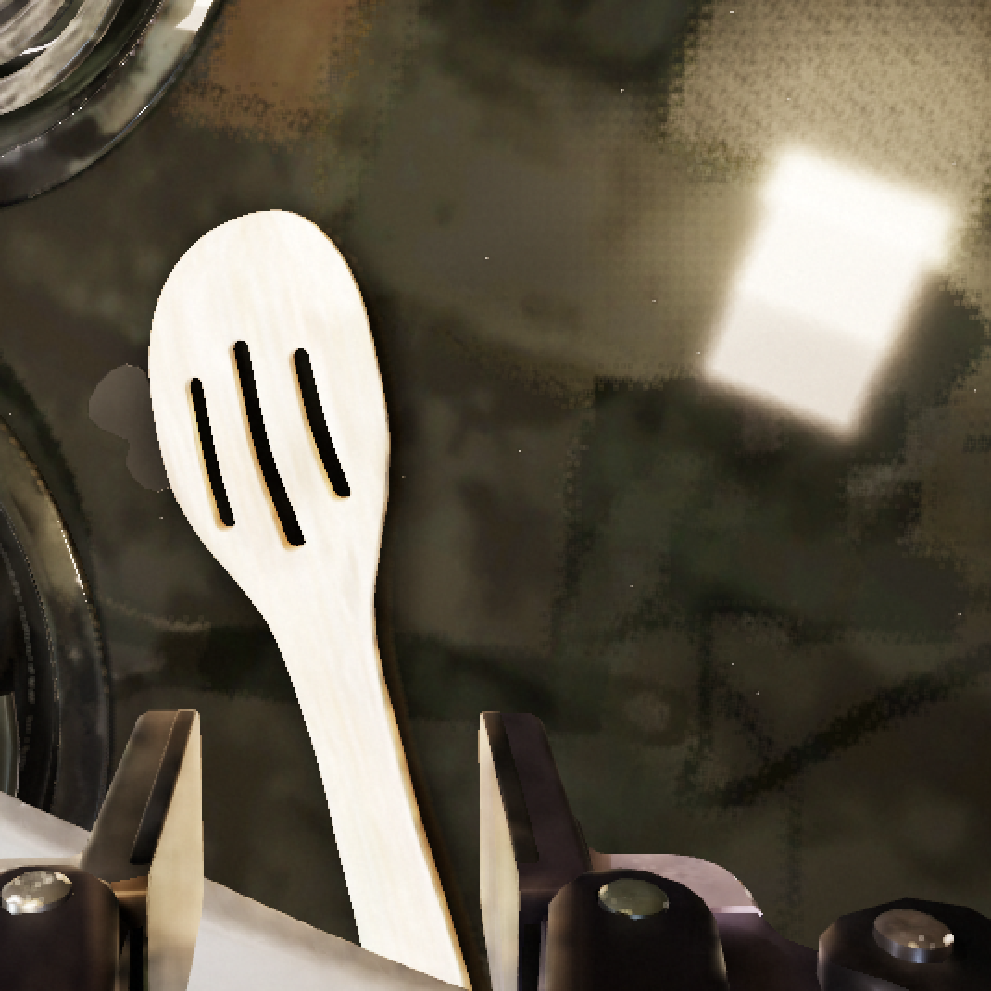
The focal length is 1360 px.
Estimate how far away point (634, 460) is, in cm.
31.3
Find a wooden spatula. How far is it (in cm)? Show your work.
Location: (299, 295)
Edge pixels: (238, 218), (355, 923)
Size in pixels = √((355 - 238)² + (923 - 218)²) = 715 px
Real size ≈ 17.2 cm
Depth = focal length × real size / size in pixels = 1360 × 17.2 / 715 = 32.7 cm
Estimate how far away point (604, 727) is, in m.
0.318
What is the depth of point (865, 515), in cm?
29.8
